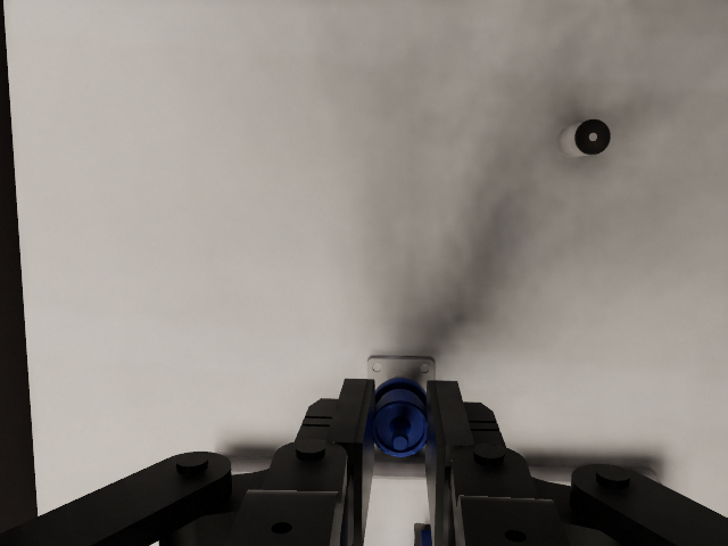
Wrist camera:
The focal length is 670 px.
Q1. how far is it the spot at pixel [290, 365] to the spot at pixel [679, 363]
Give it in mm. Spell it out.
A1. one hundred millimetres

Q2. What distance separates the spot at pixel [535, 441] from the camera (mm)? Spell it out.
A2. one hundred seventy-seven millimetres

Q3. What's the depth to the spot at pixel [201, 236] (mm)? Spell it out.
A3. one hundred seventy-four millimetres

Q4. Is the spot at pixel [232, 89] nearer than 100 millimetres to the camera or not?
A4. no

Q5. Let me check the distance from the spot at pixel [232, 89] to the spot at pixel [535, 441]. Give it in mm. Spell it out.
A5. one hundred twenty millimetres

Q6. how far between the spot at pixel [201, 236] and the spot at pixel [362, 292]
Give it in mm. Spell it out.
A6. forty-four millimetres

